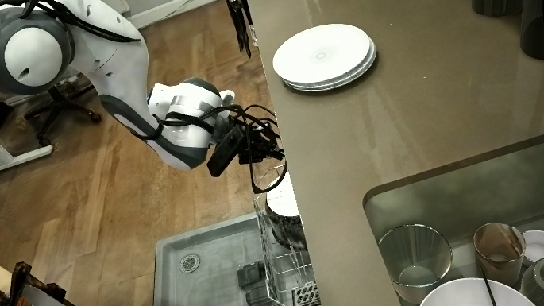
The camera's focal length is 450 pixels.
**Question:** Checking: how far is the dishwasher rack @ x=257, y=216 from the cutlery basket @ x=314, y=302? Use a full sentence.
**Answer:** The 3D distance between the dishwasher rack @ x=257, y=216 and the cutlery basket @ x=314, y=302 comes to 1.2 feet.

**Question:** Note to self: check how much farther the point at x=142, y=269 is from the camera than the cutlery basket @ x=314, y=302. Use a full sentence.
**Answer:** Along the optical axis, the point at x=142, y=269 lies beyond the cutlery basket @ x=314, y=302 by 2.6 feet.

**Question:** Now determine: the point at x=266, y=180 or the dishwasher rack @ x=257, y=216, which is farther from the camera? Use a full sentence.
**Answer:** Of the point at x=266, y=180 and the dishwasher rack @ x=257, y=216, the more remote from the camera is the point at x=266, y=180.

